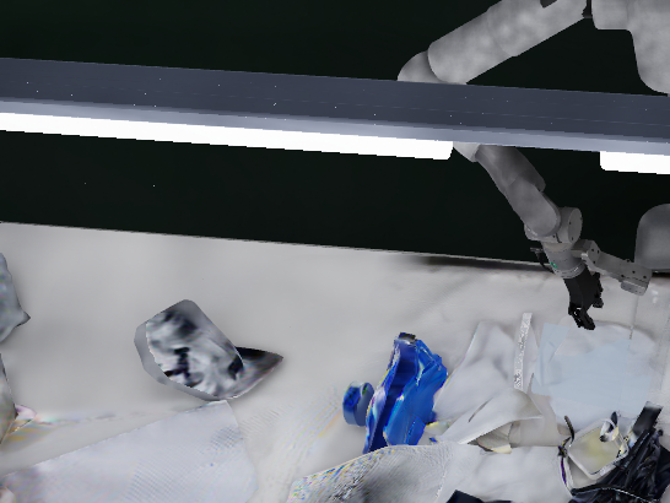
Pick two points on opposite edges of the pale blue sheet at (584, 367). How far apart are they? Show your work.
Physical size ≈ 20.0 cm
Edge pixels: (537, 357), (650, 381)
Size in pixels = √((650 - 537)² + (381 - 357)²) = 116 px
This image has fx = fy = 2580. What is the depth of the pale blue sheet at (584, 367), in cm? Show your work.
Distance from the camera = focal length · physical size / size in pixels = 2580 · 20.0 / 116 = 444.8 cm
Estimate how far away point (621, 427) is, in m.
4.298
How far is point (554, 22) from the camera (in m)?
4.101
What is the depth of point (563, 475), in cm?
424.9
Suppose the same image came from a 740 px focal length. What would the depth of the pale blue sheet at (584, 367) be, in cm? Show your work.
Distance from the camera = focal length · physical size / size in pixels = 740 · 20.0 / 116 = 127.6 cm
